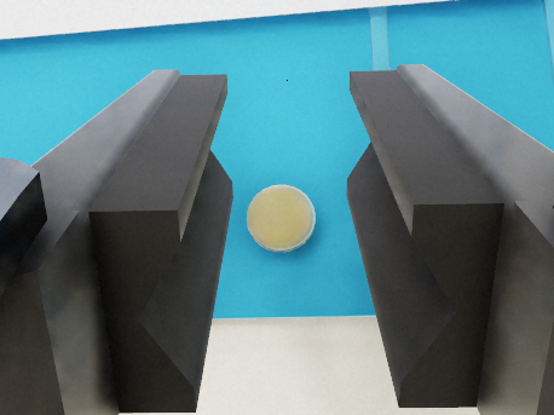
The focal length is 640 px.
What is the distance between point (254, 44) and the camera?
145mm

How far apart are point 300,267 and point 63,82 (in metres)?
0.068

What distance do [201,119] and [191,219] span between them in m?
0.013

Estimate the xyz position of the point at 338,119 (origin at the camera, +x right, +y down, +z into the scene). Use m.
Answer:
(0.014, -0.020, 0.141)

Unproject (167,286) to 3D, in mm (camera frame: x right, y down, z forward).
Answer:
(-11, 8, 66)

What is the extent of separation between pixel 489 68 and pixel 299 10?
45 millimetres

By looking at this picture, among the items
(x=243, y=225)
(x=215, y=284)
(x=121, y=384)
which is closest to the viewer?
(x=121, y=384)

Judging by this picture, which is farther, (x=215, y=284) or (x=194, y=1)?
(x=194, y=1)

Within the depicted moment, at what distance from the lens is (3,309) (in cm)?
4.2

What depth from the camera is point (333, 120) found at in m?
0.141

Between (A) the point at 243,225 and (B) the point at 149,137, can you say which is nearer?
(B) the point at 149,137

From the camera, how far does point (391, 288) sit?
7.2 cm

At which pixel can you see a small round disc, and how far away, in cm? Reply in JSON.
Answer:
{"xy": [270, 226], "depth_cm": 13.2}

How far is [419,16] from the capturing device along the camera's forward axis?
147mm

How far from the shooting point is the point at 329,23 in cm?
14.6

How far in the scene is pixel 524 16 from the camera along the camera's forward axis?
146 millimetres

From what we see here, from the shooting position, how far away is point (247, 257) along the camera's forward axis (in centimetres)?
13.3

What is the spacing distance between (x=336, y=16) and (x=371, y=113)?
0.247ft
